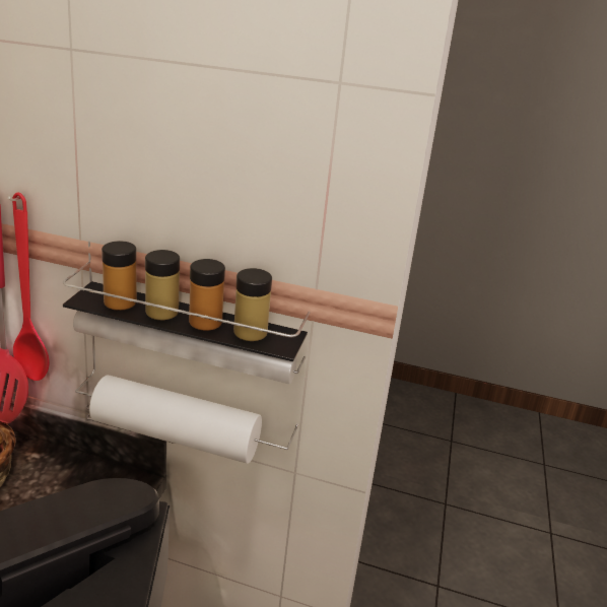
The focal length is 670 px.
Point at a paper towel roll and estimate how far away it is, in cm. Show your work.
Pixel: (230, 424)
Edge pixels: (168, 441), (181, 394)
Size in pixels = √((181 - 168)² + (441 - 394)²) = 49 px
Physical size ≈ 6.3 cm
Depth = focal length × physical size / size in pixels = 670 × 6.3 / 49 = 86.1 cm
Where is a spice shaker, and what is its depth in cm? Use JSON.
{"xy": [116, 284], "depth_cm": 83.7}
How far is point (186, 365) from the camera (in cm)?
92.4
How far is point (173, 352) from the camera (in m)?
0.851
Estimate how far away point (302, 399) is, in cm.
88.2
